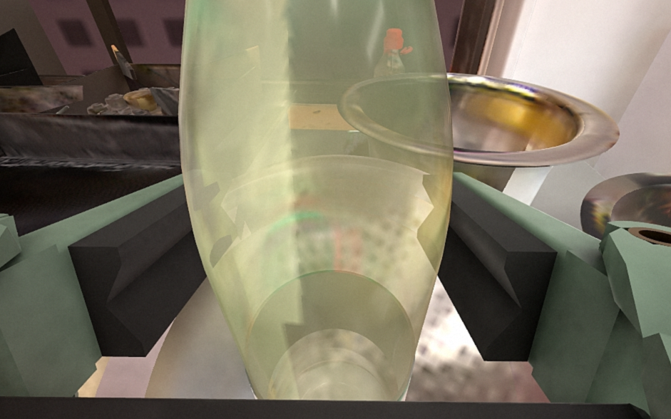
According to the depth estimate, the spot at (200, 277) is 7 centimeters from the camera.
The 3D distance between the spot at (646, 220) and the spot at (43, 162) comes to 62 centimeters.
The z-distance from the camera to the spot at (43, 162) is 33 centimeters.
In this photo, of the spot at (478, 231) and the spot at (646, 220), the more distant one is the spot at (646, 220).
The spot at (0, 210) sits 26 centimeters from the camera.
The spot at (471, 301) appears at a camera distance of 6 centimeters.
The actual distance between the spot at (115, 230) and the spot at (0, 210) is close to 33 centimeters.
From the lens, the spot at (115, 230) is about 5 centimeters away.
